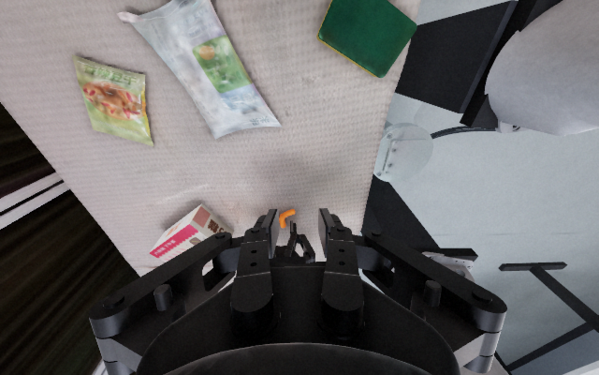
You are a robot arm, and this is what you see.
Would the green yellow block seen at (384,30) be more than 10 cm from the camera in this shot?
Yes
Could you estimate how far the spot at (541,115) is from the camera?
24.6 cm
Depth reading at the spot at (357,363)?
2.3 cm
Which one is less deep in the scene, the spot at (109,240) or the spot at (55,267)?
The spot at (55,267)
